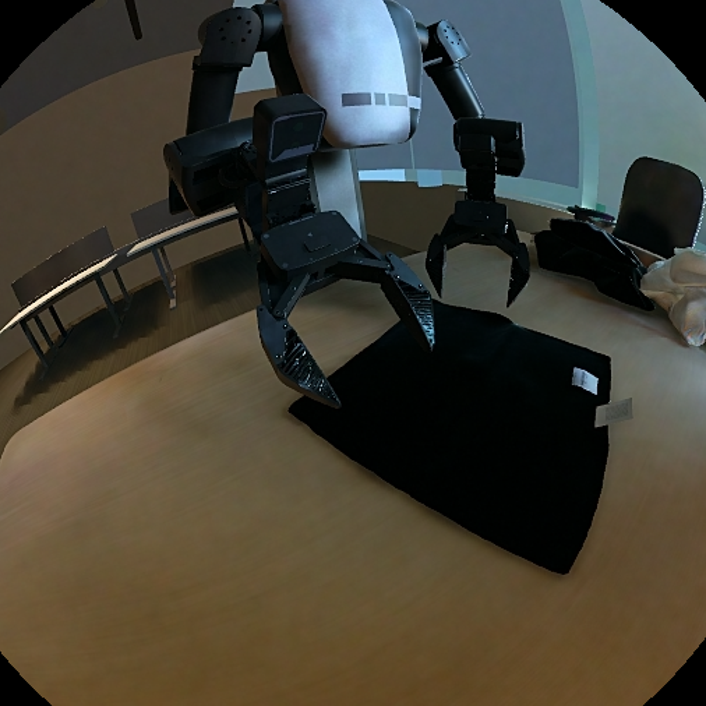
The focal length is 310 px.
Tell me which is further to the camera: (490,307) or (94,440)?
(490,307)

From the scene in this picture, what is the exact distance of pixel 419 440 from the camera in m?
0.276

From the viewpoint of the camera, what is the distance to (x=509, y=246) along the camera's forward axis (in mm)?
382

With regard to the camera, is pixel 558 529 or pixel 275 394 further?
pixel 275 394

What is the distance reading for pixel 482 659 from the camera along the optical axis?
0.116 metres

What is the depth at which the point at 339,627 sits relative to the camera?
0.152 m

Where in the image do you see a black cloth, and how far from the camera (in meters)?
(484,458), 0.249 meters

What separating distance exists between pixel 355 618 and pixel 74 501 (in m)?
0.361

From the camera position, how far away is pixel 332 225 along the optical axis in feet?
0.842

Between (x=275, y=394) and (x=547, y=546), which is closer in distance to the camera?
(x=547, y=546)

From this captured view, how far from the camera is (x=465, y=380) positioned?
0.334m

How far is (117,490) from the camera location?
0.845 ft

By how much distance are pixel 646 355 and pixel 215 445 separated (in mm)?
612

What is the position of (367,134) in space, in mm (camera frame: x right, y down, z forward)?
(27, -379, 443)

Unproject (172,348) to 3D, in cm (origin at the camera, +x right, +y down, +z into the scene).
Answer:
(-33.8, -1.3, 50.9)

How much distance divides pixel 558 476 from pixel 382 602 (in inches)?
7.17

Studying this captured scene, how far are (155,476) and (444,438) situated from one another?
0.310 m

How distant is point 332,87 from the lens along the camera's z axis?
14.59 inches
